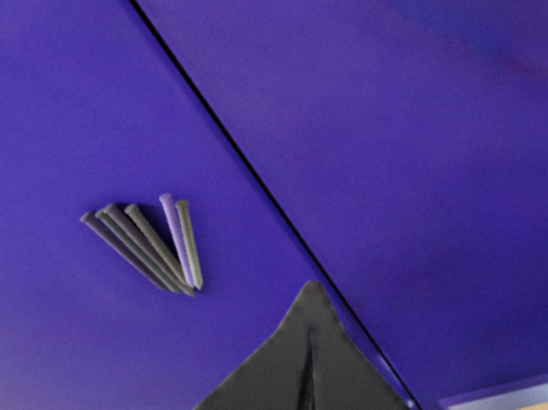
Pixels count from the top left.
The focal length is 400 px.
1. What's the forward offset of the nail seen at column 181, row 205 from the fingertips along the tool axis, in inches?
1.7 inches
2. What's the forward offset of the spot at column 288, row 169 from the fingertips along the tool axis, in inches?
1.8 inches
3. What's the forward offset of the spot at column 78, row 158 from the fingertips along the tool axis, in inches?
1.7 inches
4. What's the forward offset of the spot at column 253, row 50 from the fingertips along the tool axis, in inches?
1.6 inches
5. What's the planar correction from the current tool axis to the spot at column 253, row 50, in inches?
left 0.8 inches and up 2.5 inches
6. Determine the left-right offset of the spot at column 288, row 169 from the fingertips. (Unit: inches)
left 0.4 inches
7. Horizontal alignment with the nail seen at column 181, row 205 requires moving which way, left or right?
left
